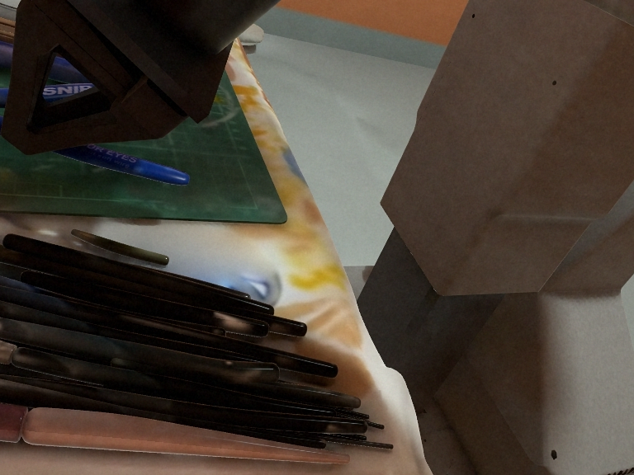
[request] the black brush located at (110, 270) further from lens than the pink brush located at (154, 436)
True or false?
[reply] True
[request] depth of pixel (281, 439)
In m, please.
[reply] 0.222
[request] Can you tell how far pixel (140, 333) is from the camera, in m?
[reply] 0.239
[request] What's the distance to pixel (575, 270) from the camera position, in m?
[reply] 0.772
[request] For this image, determine the depth of pixel (507, 436). In m, please.
[reply] 0.765
[request] I want to know how far pixel (527, 406) is from the camera. In m, please.
[reply] 0.752
